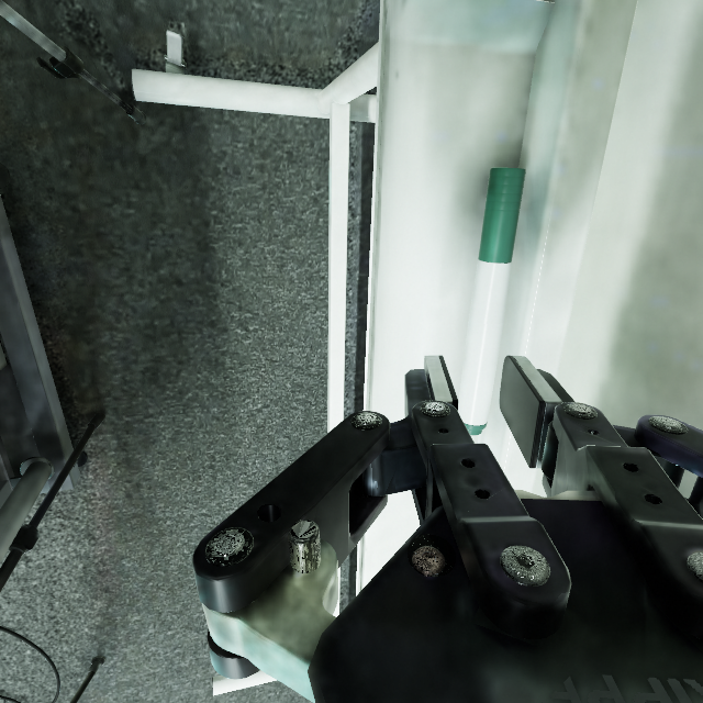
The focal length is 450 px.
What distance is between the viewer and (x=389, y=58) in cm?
18.2

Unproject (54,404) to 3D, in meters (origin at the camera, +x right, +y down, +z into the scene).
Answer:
(-0.540, 0.097, 0.813)

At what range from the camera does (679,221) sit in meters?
0.45

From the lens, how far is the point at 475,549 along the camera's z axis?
0.07 meters

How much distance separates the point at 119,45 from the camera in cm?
67.8

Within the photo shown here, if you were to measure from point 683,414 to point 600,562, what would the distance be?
0.49 m

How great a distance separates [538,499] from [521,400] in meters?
0.06

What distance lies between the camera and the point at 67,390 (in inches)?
33.22

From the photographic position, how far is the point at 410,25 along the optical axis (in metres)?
0.18

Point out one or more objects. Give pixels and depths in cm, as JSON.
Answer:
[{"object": "green marker", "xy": [493, 305], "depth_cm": 21.9}]

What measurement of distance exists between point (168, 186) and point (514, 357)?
0.77 meters

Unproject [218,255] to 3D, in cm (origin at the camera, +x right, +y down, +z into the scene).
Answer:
(-24.5, -17.6, 82.2)

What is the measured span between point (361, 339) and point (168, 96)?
0.54 meters

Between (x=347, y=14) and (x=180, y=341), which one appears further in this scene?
(x=180, y=341)

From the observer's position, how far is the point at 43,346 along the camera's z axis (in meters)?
0.79

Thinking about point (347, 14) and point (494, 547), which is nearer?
point (494, 547)

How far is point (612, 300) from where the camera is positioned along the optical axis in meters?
0.53

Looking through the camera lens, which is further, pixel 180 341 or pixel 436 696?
pixel 180 341
